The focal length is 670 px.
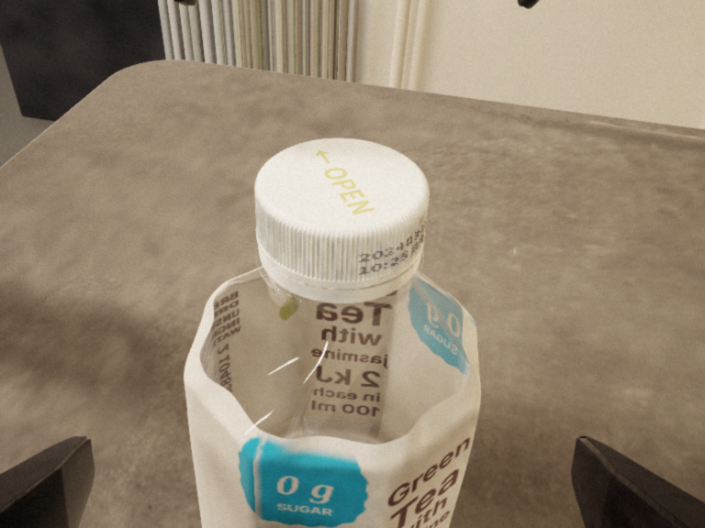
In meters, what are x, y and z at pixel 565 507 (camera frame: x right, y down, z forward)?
(0.095, 0.109, 0.300)

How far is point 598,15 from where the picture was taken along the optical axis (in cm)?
107.3

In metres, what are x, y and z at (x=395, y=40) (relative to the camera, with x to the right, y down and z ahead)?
(0.076, -0.399, 1.201)

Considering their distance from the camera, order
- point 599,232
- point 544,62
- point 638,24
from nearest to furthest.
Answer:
point 599,232 < point 638,24 < point 544,62

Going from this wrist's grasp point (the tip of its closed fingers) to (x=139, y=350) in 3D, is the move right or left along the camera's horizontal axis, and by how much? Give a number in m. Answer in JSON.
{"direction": "left", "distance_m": 0.112}

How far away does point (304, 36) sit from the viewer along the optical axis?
135.2 centimetres

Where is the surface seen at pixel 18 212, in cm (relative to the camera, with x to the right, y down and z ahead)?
(-22.4, -3.5, 45.2)

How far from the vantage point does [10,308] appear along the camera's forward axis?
1.253 feet

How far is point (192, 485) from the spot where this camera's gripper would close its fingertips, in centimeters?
20.1

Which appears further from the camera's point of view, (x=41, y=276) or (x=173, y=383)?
(x=41, y=276)

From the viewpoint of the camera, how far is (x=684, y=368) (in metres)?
0.37

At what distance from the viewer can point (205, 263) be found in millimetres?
420

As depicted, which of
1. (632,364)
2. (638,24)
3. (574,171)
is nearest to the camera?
(632,364)

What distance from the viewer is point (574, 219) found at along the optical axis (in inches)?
18.64

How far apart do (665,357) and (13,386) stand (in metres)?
0.35

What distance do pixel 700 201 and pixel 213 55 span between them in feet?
3.76

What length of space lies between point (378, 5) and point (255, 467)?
51.80 inches

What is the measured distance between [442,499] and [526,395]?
0.711 feet

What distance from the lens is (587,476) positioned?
117 mm

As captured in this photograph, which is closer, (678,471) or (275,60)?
(678,471)

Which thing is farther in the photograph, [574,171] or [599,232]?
[574,171]

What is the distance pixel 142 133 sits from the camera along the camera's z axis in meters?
0.54

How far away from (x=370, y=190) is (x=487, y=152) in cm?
44.7

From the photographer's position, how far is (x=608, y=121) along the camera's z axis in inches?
23.28

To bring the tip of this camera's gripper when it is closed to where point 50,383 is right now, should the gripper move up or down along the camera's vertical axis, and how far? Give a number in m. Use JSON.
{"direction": "down", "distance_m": 0.025}

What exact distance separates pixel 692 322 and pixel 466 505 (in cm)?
19.3

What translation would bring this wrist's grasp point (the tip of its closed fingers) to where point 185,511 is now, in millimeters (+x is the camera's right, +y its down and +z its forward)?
(-70, 72, 168)
